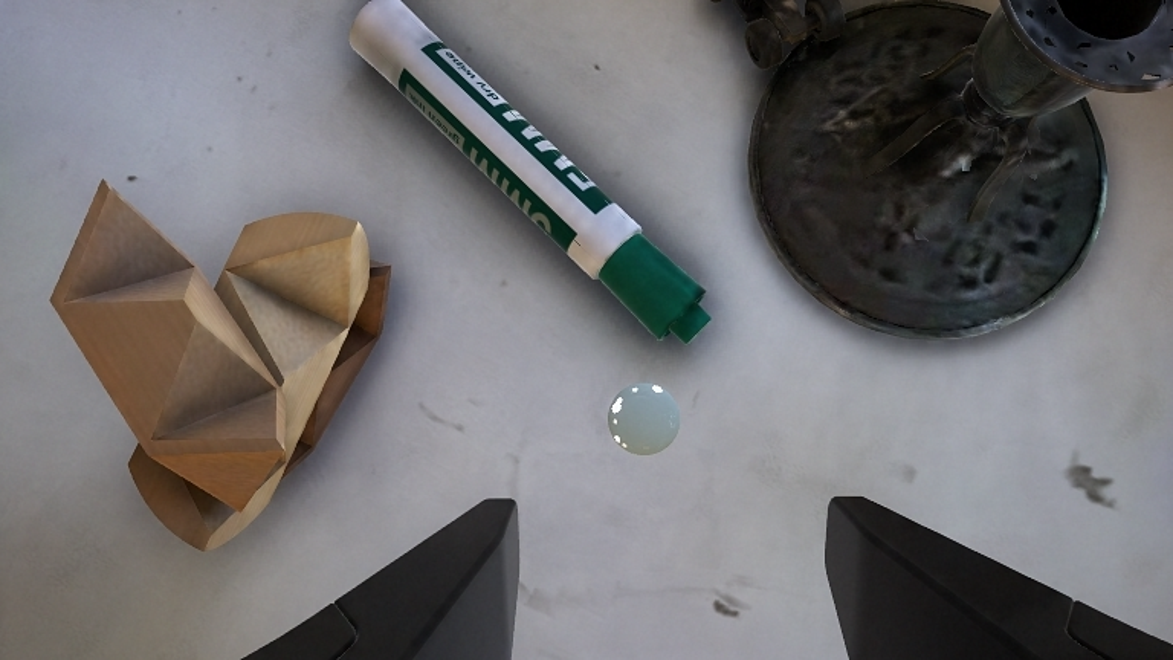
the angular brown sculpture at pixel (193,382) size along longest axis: 2.3 inches
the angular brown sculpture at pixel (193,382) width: 1.1 inches
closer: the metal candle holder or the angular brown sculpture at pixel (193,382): the angular brown sculpture
